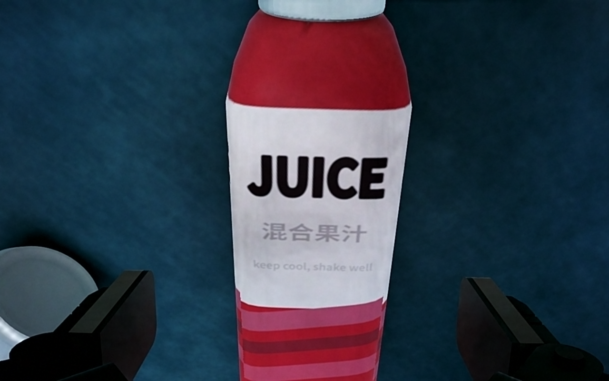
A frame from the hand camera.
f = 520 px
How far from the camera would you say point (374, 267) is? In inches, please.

~6.9 inches

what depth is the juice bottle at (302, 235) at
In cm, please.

~17.0 centimetres

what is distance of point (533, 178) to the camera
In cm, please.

~22.3 centimetres

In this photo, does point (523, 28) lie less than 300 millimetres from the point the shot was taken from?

yes

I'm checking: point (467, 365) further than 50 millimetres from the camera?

yes

